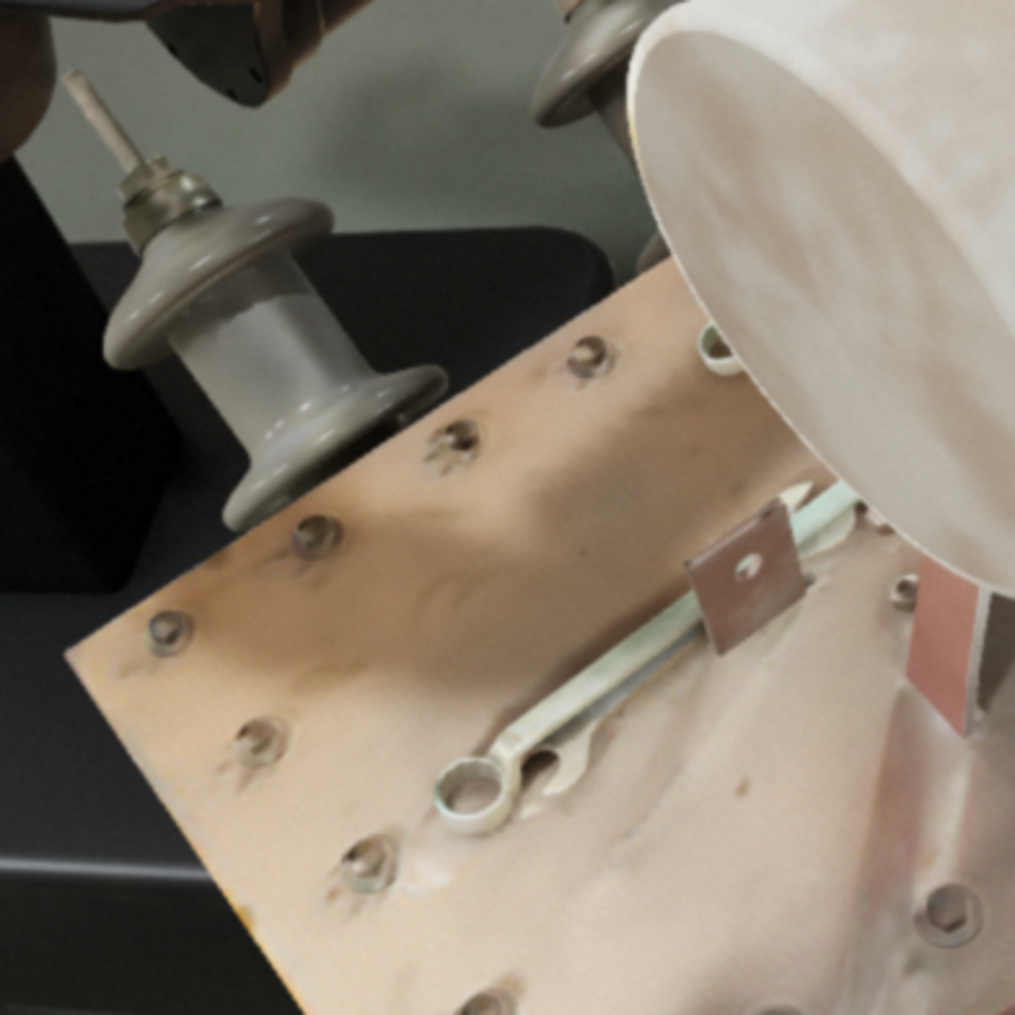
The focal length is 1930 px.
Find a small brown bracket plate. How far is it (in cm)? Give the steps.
Location: (749, 589)
Edge pixels: (700, 610), (794, 544)
Size in pixels = sqrt((794 - 700)^2 + (610 - 544)^2) = 115 px
True size ≈ 4.6 cm
Depth = focal length * true size / size in pixels = 1930 * 4.6 / 115 = 77.2 cm
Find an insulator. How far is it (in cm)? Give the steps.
Location: (317, 381)
Edge pixels: (103, 343), (311, 199)
Size in pixels = sqrt((311 - 103)^2 + (343 - 199)^2) = 253 px
True size ≈ 12.0 cm
Depth = focal length * true size / size in pixels = 1930 * 12.0 / 253 = 91.5 cm
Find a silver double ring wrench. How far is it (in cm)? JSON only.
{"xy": [519, 734], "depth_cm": 73.8}
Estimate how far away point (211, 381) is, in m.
0.932
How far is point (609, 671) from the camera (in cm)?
75.1
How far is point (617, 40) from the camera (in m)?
0.951
